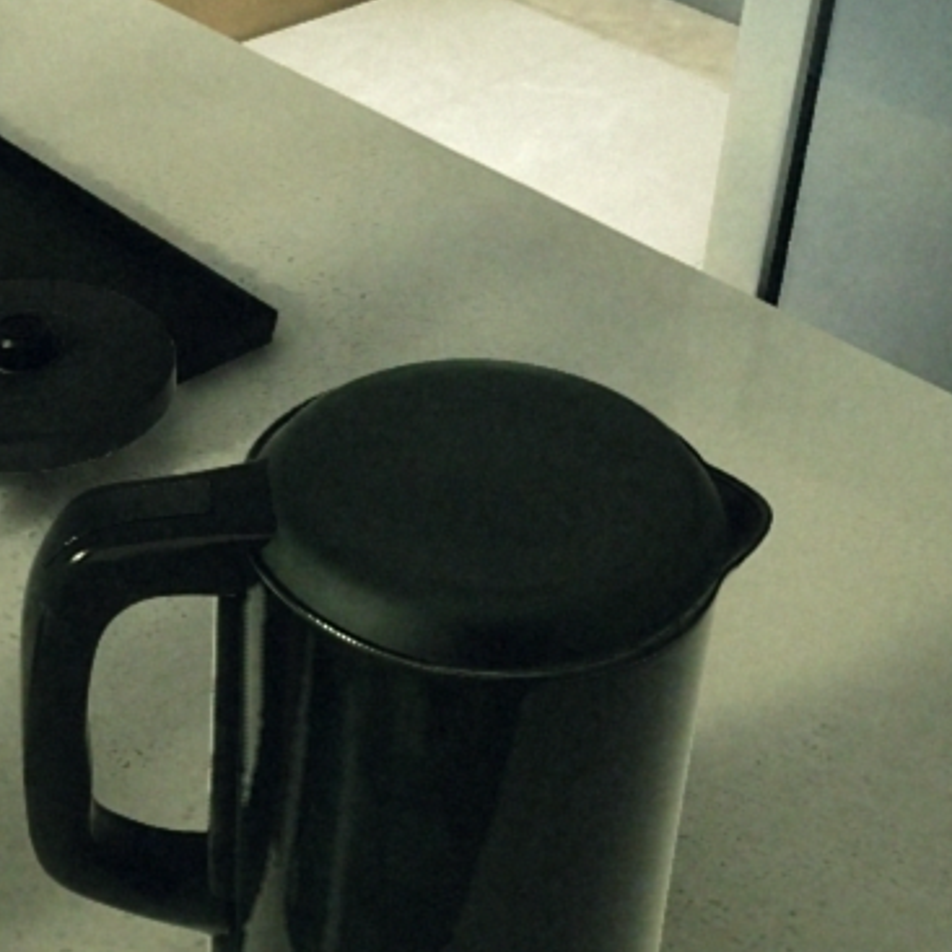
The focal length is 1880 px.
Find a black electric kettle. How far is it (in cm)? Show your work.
Pixel: (416, 693)
Edge pixels: (21, 715), (697, 715)
Size in the image = 697 - 21 = 676 px
Physical size ≈ 18.1 cm
Distance from the camera = focal length · physical size / size in the image = 1880 · 18.1 / 676 = 50.3 cm
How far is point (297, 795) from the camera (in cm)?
50.3
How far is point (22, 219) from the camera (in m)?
1.05
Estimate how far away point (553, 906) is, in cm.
50.7
